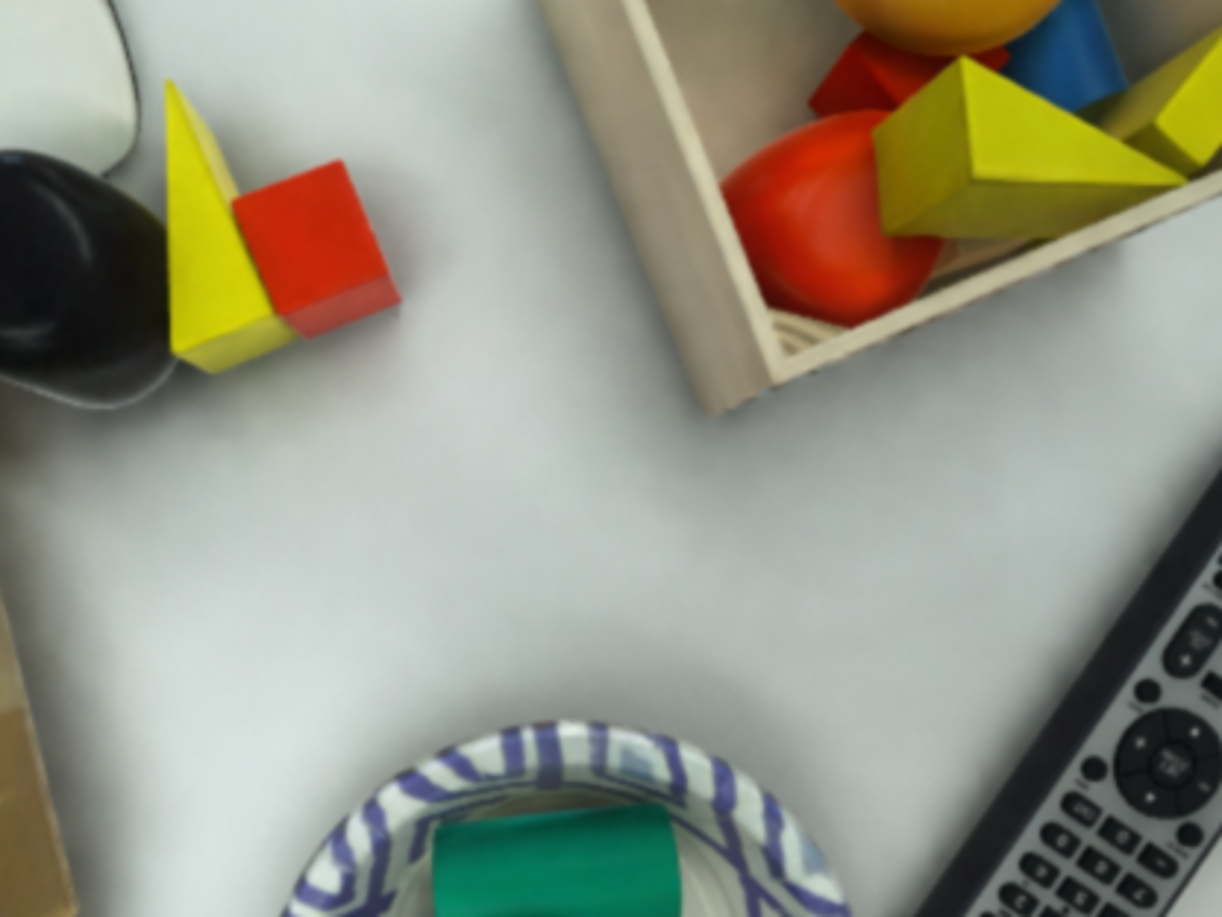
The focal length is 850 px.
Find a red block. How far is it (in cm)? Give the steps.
Location: (333, 277)
Opposite edges: (286, 179), (346, 322)
Span in the image = √((346 - 286)² + (322 - 179)²) = 155 px
Physical span ≈ 3.7 cm
Depth = focal length · physical span / span in the image = 850 · 3.7 / 155 = 20.3 cm
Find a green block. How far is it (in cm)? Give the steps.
Location: (586, 853)
Opposite edges: (432, 888), (678, 862)
Span in the image = √((678 - 432)² + (888 - 862)²) = 247 px
Physical span ≈ 6.0 cm
Depth = focal length · physical span / span in the image = 850 · 6.0 / 247 = 20.6 cm
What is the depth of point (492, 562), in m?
0.239
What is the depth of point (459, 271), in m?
0.234
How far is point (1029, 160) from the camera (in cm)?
17.2
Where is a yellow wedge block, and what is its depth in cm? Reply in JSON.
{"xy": [1050, 177], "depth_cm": 17.4}
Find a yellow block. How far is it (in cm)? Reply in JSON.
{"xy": [212, 268], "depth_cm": 20.3}
